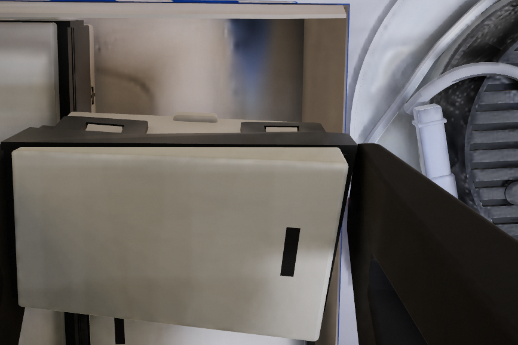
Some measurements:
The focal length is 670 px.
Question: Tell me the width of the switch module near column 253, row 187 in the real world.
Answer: ~1.5 inches

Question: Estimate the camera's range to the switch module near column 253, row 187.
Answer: ~2.9 inches

